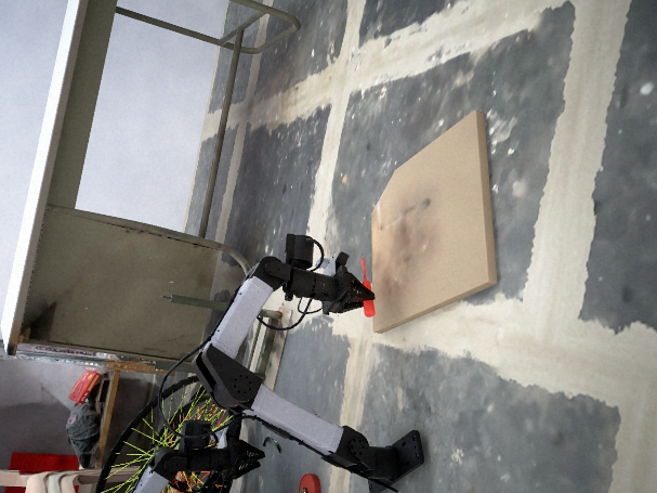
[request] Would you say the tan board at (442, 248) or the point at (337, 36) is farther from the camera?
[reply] The point at (337, 36)
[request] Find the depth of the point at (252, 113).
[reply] 2.86 m
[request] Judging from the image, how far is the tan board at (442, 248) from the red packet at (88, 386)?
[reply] 2.03 m
